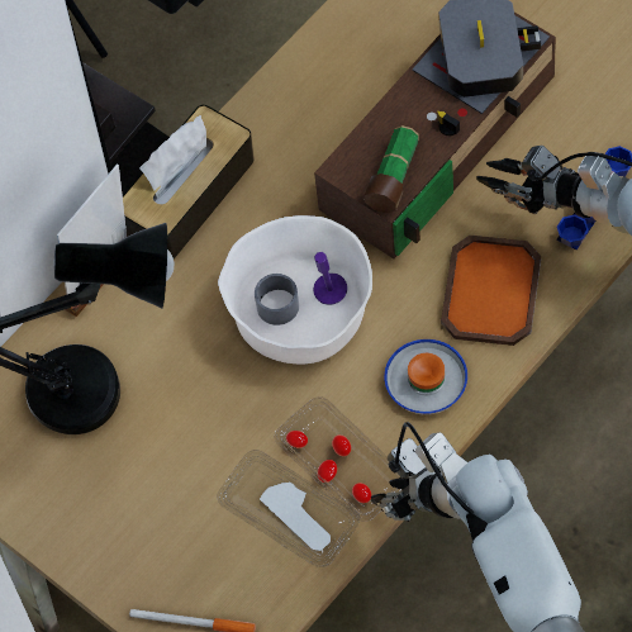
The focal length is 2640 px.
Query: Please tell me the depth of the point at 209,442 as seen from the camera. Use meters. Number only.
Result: 3.98
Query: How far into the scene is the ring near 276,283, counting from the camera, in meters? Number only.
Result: 4.07
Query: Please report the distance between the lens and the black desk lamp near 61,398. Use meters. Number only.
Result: 3.99
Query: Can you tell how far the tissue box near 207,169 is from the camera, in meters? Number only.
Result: 4.11
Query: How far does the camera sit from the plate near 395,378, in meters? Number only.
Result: 4.01
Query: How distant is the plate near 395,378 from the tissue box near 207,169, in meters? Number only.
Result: 0.45
